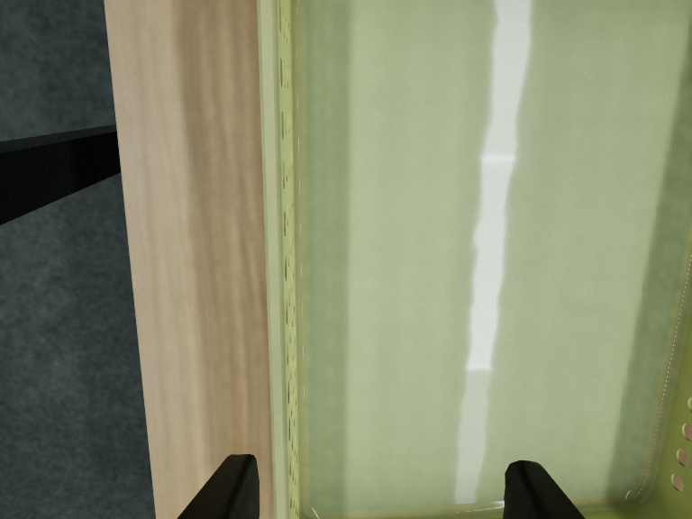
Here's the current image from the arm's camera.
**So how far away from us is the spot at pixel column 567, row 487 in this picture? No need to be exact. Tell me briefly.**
Around 29 centimetres.

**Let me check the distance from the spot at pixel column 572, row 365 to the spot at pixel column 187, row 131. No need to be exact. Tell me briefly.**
Just about 21 centimetres.

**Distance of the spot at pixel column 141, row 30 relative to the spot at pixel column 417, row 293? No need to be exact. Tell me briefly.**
Estimated: 16 centimetres.

